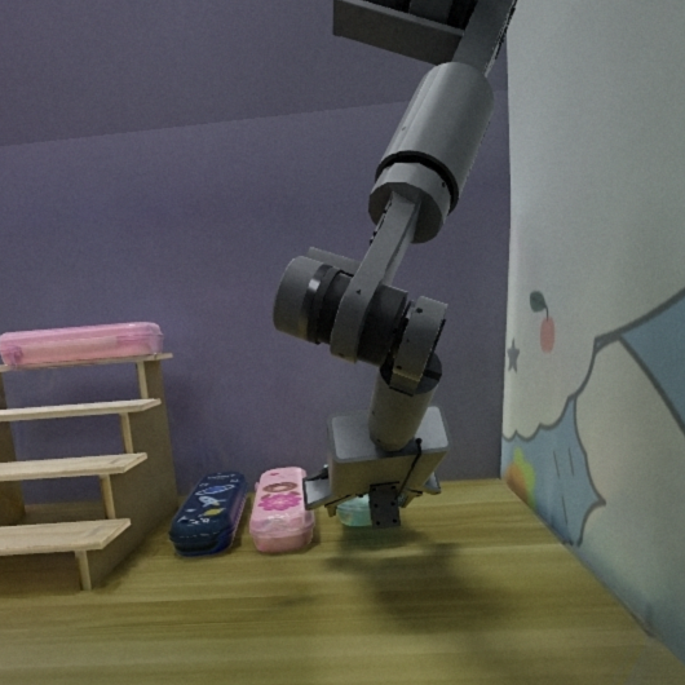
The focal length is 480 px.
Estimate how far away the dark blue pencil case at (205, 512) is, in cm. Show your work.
True span ≈ 7.6 cm
Opposite edges: (182, 505), (238, 523)
Apparent span = √((238 - 182)² + (523 - 505)²) = 59 px
Distance = focal length × true span / apparent span = 480 × 7.6 / 59 = 61.8 cm
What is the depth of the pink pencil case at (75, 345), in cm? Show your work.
True span ≈ 21.5 cm
Opposite edges: (0, 352), (164, 338)
Apparent span = √((164 - 0)² + (352 - 338)²) = 165 px
Distance = focal length × true span / apparent span = 480 × 21.5 / 165 = 62.5 cm
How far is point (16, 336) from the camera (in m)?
0.638
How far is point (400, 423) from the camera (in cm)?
32.7
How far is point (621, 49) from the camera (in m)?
0.403
